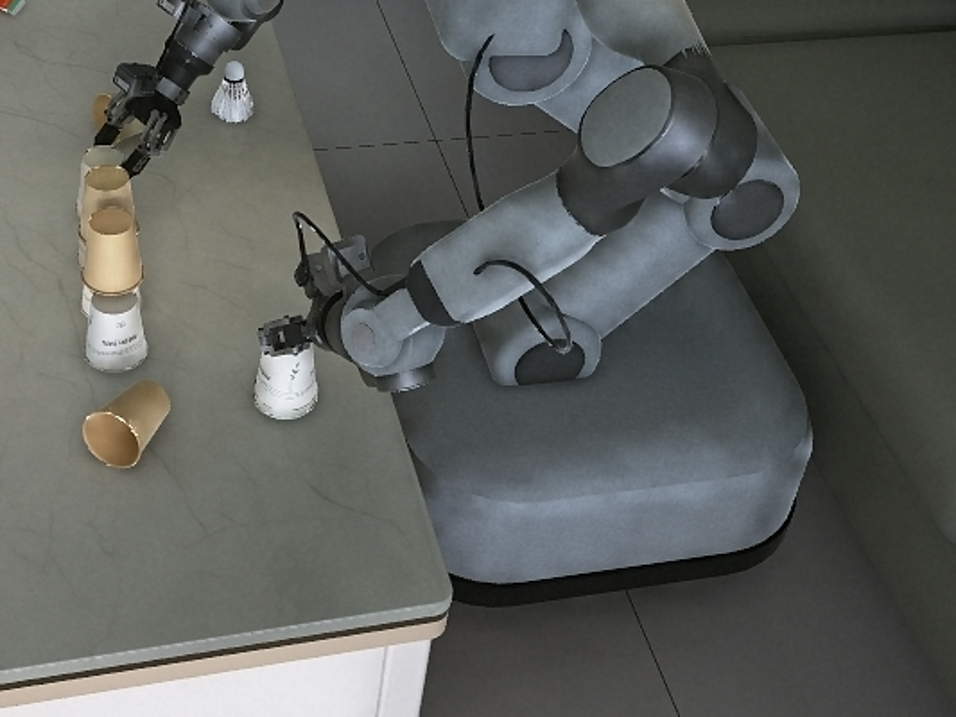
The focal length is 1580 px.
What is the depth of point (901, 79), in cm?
255.8
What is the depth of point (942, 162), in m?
2.38
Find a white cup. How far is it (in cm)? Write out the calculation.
Position in the image: (110, 332)
Endpoints: (112, 295), (116, 372)
Apparent span = sqrt((116 - 112)**2 + (372 - 295)**2) = 77 px
Actual span ~ 9.3 cm
Distance = focal length * actual span / apparent span = 1580 * 9.3 / 77 = 190.8 cm
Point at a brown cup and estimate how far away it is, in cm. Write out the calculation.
Position in the image: (122, 273)
Endpoints: (112, 206), (112, 295)
Apparent span = 295 - 206 = 89 px
Actual span ~ 10.3 cm
Distance = focal length * actual span / apparent span = 1580 * 10.3 / 89 = 182.9 cm
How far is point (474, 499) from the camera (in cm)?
200.6
